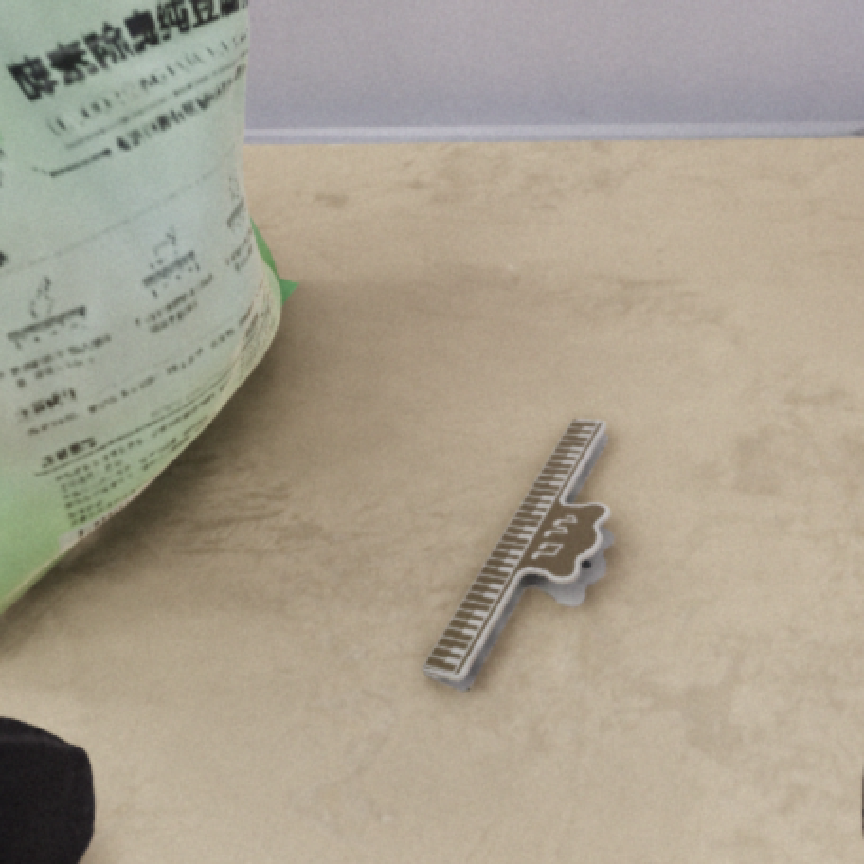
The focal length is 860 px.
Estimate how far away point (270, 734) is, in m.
0.326
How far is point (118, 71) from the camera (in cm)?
28.4
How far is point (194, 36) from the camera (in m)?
0.304
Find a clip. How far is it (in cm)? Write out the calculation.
Location: (540, 556)
Endpoints: (500, 539), (585, 591)
Apparent size = sqrt((585 - 500)^2 + (591 - 539)^2) = 100 px
Physical size ≈ 4.3 cm
Distance = focal length * physical size / apparent size = 860 * 4.3 / 100 = 37.0 cm
